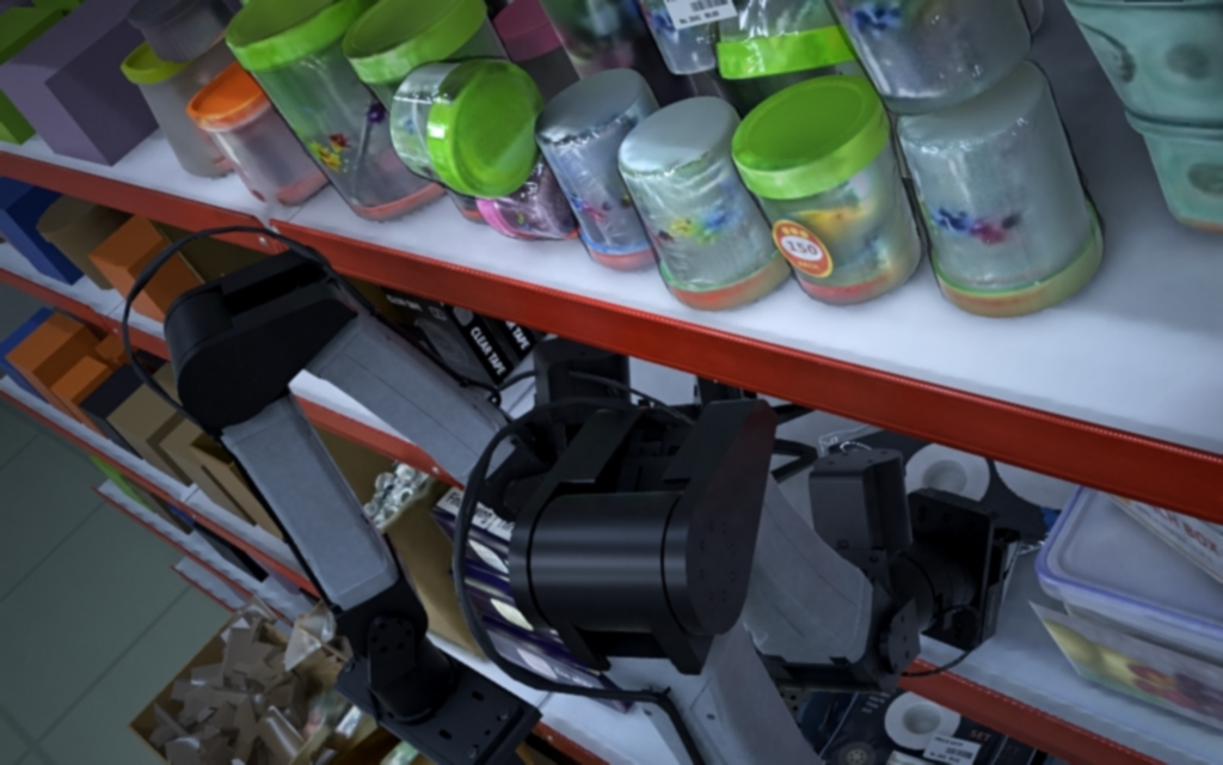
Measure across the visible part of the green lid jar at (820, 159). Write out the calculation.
Real size ~ 13.0 cm
Edges: (785, 88), (887, 293)
Apparent size = sqrt((887 - 785)**2 + (293 - 88)**2) = 229 px
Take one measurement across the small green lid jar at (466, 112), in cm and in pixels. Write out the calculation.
Real size ~ 8.9 cm
Edges: (462, 196), (469, 56)
Apparent size = sqrt((469 - 462)**2 + (196 - 56)**2) = 140 px
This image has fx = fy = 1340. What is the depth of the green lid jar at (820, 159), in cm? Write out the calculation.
Distance from the camera = focal length * real size / apparent size = 1340 * 13.0 / 229 = 76.1 cm
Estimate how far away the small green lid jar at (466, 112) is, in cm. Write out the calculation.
Distance from the camera = focal length * real size / apparent size = 1340 * 8.9 / 140 = 85.2 cm
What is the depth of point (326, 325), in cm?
88.9
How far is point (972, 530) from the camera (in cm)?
90.5
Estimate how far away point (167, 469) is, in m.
2.174
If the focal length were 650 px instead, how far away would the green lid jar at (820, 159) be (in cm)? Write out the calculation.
Distance from the camera = focal length * real size / apparent size = 650 * 13.0 / 229 = 36.9 cm
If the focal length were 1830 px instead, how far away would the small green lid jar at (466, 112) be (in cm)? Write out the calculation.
Distance from the camera = focal length * real size / apparent size = 1830 * 8.9 / 140 = 116.3 cm
